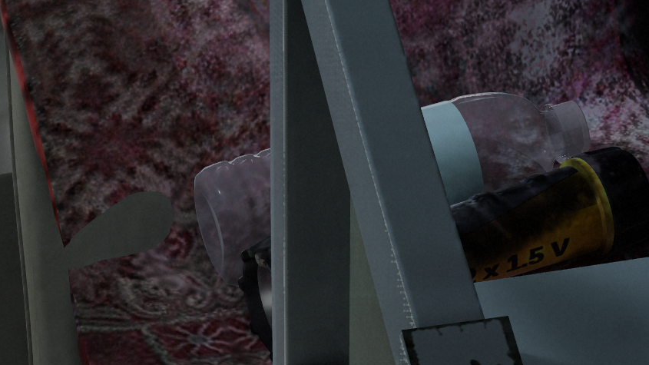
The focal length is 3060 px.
From this vantage point, how far off is the spot at (x=87, y=201), in m? A rough figure will do.
1.5
Give me the depth of the spot at (x=249, y=113). Report lengths in m. A rough figure will do.
1.5
what is distance of the spot at (x=366, y=263) to the camera
Report lengths in m. A rough figure will do.
1.0
the depth at the spot at (x=233, y=85), in m? A rough figure will do.
1.5
